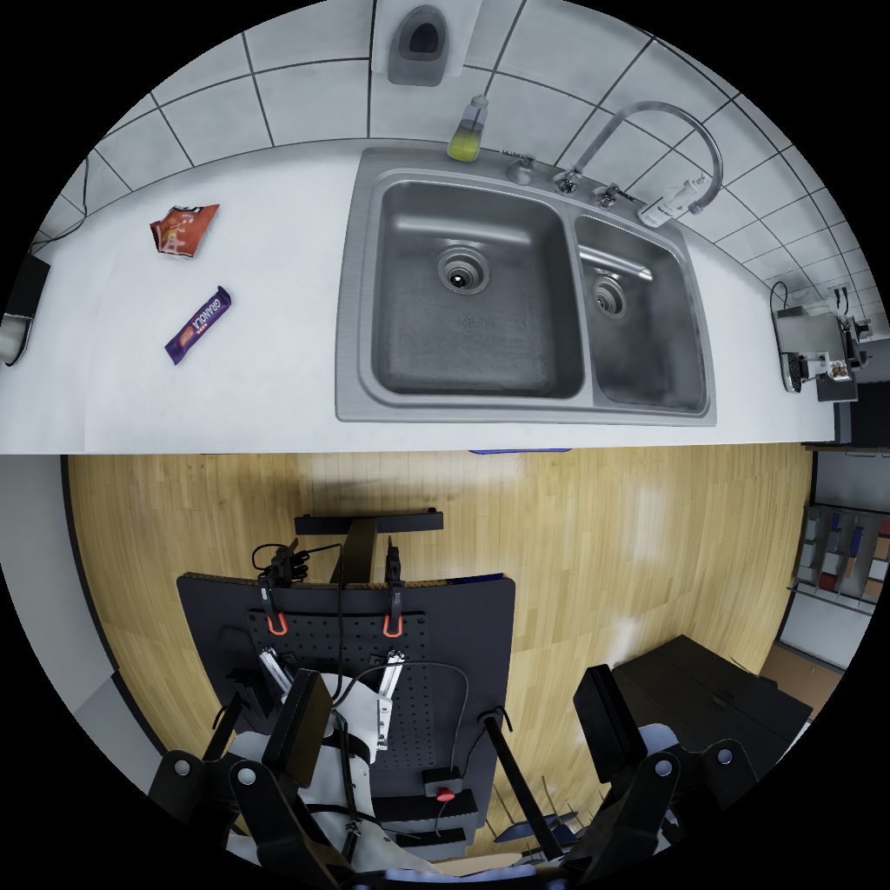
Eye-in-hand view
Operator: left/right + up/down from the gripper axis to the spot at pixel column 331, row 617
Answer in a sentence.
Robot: The alignment correction needed for the spot at pixel column 331, row 617 in the end effector's frame is 179mm left and 260mm down.
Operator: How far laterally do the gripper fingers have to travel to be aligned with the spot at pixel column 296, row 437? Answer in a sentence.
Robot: The lateral shift required before the jaws line up with the spot at pixel column 296, row 437 is 212mm left.
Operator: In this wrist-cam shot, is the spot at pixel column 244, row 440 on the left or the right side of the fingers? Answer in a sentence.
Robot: Relative to the end effector, the spot at pixel column 244, row 440 falls on the left.
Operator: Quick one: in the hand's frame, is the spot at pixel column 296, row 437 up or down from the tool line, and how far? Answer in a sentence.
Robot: Relative to where the jaws point in the wrist view, the spot at pixel column 296, row 437 is 11mm up.
